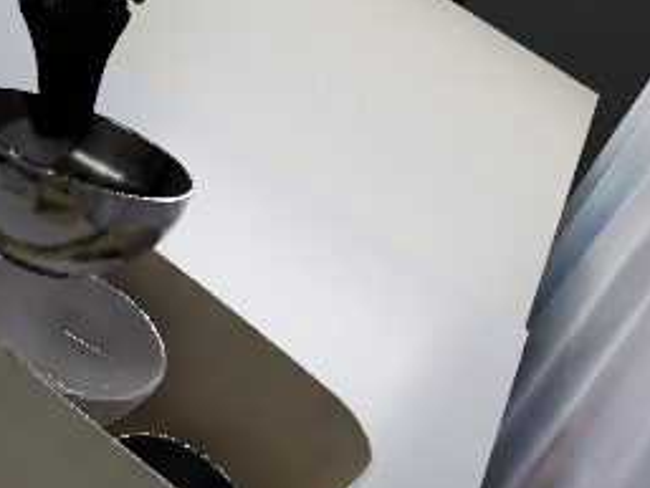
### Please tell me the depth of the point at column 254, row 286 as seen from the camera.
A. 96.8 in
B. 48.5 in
B

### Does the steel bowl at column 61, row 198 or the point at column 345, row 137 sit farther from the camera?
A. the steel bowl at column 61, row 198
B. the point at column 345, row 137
B

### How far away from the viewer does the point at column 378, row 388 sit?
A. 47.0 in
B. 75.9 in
A

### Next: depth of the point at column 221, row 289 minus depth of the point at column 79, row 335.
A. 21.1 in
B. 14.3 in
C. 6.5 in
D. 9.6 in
B

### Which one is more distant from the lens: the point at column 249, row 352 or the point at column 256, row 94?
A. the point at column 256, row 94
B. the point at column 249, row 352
A

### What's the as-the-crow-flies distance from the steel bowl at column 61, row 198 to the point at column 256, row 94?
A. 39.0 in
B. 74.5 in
A

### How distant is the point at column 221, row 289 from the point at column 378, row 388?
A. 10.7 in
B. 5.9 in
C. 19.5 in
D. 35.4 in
B

